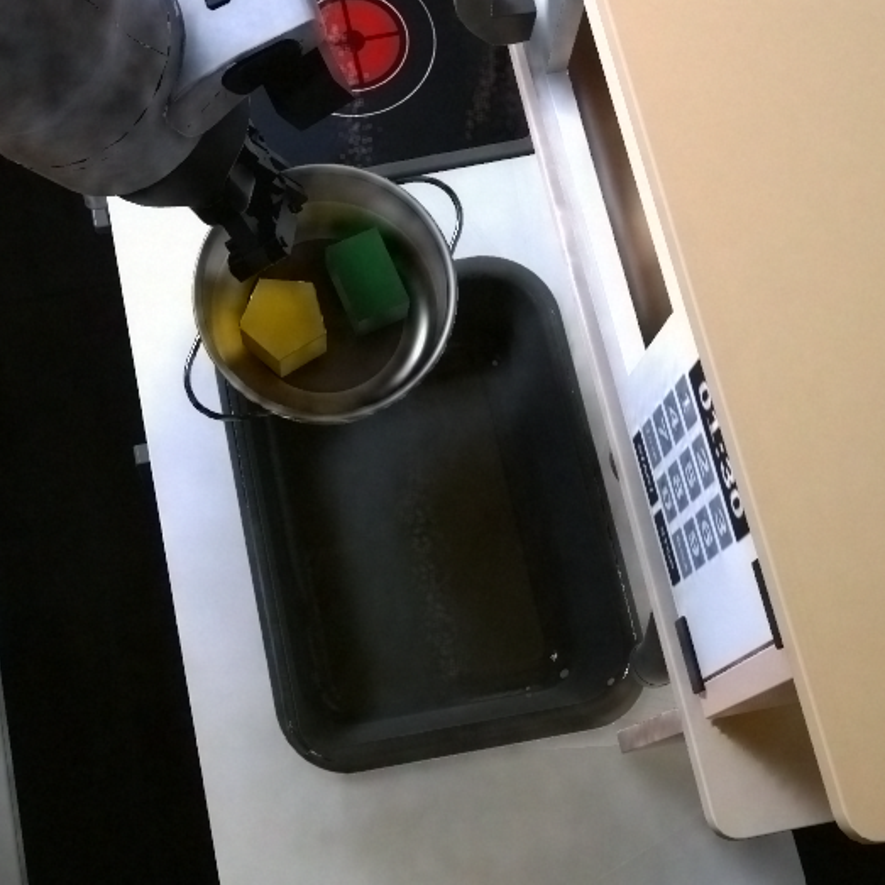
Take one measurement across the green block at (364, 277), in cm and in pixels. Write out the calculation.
Actual size: about 4.7 cm
Edges: (347, 238), (386, 324)
Size in pixels = sqrt((386 - 347)^2 + (324 - 238)^2) = 94 px
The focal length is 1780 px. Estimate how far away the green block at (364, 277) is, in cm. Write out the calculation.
Distance = focal length * actual size / size in pixels = 1780 * 4.7 / 94 = 89.0 cm
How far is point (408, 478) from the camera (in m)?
0.952
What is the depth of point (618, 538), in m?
0.871
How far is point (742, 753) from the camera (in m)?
0.585
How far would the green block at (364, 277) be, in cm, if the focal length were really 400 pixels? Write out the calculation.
Distance = focal length * actual size / size in pixels = 400 * 4.7 / 94 = 20.0 cm
